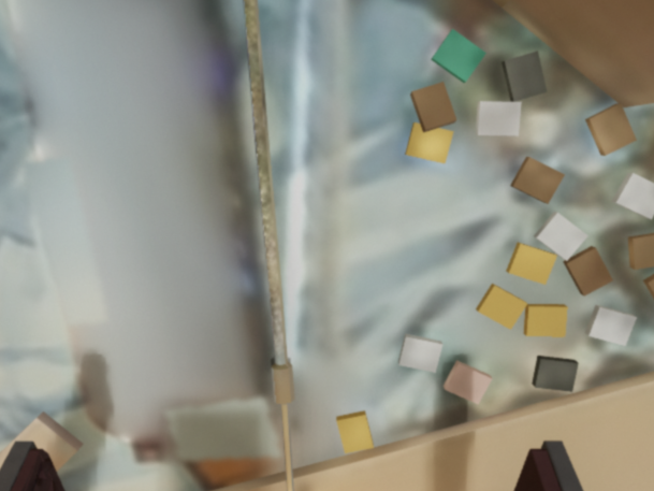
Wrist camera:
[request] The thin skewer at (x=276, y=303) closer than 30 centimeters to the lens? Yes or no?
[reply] yes
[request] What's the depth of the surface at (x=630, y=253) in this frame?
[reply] ~15.5 centimeters
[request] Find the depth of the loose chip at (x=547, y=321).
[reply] ~15.8 centimeters
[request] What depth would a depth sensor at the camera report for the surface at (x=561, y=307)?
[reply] ~15.7 centimeters
